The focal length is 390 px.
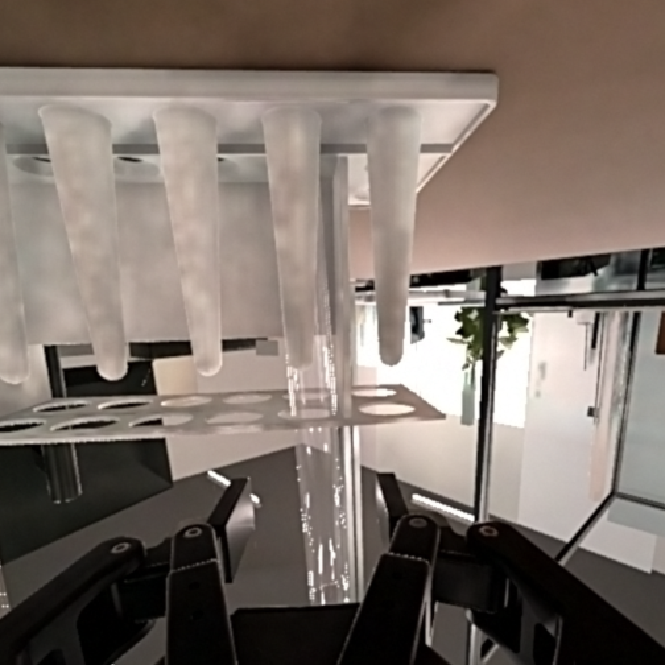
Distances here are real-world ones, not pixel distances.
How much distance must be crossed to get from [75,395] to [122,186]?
686mm

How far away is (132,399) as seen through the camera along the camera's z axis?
19.3 cm

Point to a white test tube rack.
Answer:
(16, 145)

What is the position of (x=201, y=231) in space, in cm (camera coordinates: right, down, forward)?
(-3.6, -2.5, 11.2)

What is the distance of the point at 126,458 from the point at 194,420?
0.748 m

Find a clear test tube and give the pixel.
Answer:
(313, 462)

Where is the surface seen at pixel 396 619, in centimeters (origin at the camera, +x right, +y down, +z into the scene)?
(1.2, 5.5, 6.6)

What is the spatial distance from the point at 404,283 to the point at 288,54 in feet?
0.194

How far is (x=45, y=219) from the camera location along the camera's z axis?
16.1cm

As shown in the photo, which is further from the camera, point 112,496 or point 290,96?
point 112,496

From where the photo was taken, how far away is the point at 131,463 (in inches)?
30.16

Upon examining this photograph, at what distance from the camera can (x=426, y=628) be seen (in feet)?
0.264

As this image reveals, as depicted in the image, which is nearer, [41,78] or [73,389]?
[41,78]

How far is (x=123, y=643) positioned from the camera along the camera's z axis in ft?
0.298

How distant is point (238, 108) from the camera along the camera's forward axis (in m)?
0.111

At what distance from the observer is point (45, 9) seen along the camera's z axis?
0.084 meters

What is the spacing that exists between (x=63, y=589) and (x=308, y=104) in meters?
0.132

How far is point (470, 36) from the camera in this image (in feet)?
0.313

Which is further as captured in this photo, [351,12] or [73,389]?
[73,389]
